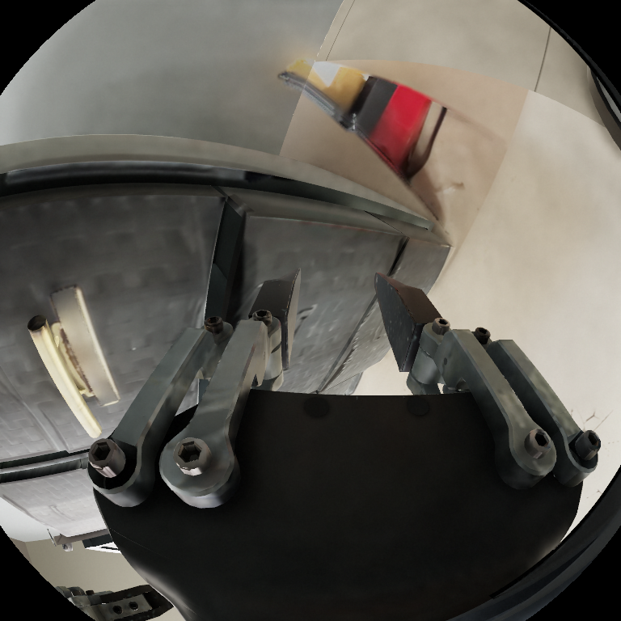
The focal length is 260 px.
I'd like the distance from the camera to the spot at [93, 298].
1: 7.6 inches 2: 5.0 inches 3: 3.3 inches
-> 2: 5.0 inches
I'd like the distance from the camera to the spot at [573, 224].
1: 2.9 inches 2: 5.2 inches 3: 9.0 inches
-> 3: 9.0 inches
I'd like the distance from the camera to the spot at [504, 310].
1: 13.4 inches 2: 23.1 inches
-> 1: 13.4 inches
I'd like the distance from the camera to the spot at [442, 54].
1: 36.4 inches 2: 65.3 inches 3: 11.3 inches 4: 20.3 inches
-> 3: 11.3 inches
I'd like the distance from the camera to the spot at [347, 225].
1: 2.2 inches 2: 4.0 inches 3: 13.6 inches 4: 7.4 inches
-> 4: 7.4 inches
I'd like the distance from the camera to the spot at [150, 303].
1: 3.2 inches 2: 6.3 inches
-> 2: 6.3 inches
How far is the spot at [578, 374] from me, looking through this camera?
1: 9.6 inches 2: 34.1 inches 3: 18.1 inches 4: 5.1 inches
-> 1: 9.6 inches
